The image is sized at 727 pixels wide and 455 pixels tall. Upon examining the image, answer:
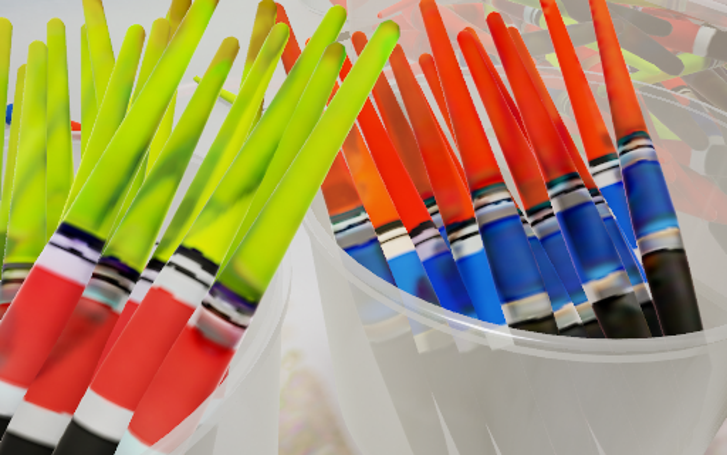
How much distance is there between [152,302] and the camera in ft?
0.384

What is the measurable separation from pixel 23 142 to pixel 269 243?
0.063 m

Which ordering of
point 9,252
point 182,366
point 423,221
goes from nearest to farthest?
point 182,366, point 9,252, point 423,221

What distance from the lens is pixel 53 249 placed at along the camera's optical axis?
12.1 cm

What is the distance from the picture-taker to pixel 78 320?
0.400ft

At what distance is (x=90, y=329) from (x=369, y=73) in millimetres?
63

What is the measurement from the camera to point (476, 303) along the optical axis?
6.15 inches

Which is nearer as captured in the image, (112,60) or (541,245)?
(112,60)

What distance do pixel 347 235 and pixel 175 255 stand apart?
0.134ft

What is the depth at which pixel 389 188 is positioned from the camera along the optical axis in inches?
6.47

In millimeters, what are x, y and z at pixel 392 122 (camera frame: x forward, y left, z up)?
(171, -7, 25)

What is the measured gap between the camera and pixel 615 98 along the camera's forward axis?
176 mm

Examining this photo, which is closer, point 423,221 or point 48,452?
point 48,452

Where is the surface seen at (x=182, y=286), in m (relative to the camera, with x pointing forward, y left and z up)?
(0.118, 0.030, -0.010)

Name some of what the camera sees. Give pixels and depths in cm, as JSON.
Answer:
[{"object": "fishing float", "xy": [111, 390], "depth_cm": 11.3}]

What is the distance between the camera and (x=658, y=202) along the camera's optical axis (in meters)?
0.164

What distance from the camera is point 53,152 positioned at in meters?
0.146

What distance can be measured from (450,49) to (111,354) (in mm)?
95
